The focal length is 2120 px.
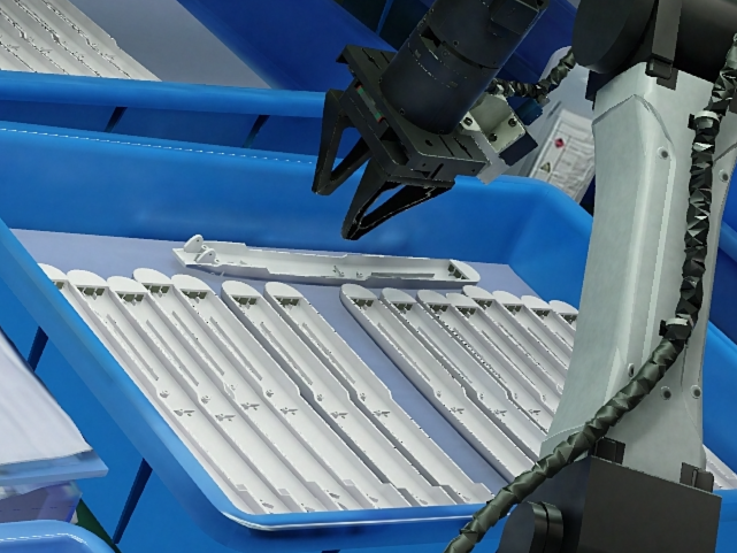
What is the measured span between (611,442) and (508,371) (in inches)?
19.35

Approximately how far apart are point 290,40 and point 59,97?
44.1cm

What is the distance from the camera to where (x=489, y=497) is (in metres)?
1.219

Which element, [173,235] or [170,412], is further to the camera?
[173,235]

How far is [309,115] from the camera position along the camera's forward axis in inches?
59.48

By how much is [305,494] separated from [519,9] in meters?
0.315

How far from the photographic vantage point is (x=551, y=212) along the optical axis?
1.559 metres

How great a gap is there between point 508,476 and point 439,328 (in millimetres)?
163

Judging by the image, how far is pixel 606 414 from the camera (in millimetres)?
899

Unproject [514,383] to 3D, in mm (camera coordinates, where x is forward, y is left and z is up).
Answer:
(1393, -96, -70)

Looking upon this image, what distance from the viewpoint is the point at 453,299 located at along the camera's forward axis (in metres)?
1.447

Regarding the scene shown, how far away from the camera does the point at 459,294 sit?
1.458 m

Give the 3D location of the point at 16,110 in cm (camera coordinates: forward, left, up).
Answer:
(133.6, 22.2, 10.4)

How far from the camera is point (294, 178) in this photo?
1392 millimetres

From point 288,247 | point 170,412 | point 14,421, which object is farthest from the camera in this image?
point 288,247

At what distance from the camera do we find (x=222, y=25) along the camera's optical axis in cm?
179.0

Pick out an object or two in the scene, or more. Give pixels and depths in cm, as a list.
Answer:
- long plastic strip (212,440): 115.9 cm
- long plastic channel (232,255): 136.9 cm
- long plastic casing (480,299): 147.0 cm

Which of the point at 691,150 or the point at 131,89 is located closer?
the point at 691,150
